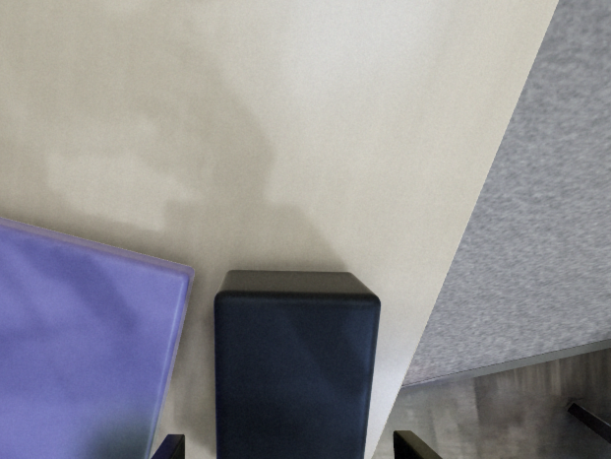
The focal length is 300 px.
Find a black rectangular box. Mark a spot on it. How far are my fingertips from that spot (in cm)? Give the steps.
Where the fingertips would meet: pixel (287, 445), depth ~ 13.5 cm
Black rectangular box: pixel (272, 325), depth ~ 13.2 cm
Ahead = object depth - fingertip depth = 13.2 - 13.5 = -0.3 cm
Right of the fingertips ~ -0.7 cm
Down from the fingertips ~ -5.5 cm
Distance = sqrt(ahead**2 + right**2 + down**2) = sqrt((-0.3)**2 + (-0.7)**2 + (-5.5)**2) = 5.6 cm
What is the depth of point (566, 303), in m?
0.96
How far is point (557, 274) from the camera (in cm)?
94.1
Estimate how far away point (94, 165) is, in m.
0.16
